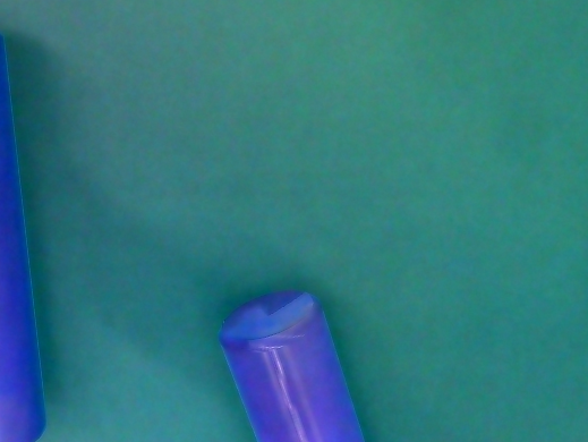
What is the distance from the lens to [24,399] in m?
0.123

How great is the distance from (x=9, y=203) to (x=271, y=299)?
0.150ft

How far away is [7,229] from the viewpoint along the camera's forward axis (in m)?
0.115

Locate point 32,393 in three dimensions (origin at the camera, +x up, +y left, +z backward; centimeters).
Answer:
(-2.8, 4.3, -12.5)

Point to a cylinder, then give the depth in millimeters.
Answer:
[320, 438], 127 millimeters

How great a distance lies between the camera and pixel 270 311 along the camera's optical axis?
0.130 metres

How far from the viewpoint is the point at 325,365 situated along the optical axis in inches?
4.93

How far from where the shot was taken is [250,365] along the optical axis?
0.122 m

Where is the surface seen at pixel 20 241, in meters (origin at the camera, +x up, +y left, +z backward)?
(-0.003, 0.042, -0.118)

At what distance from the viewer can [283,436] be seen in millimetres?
126

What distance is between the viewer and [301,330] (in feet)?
0.398

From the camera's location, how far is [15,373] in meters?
0.121
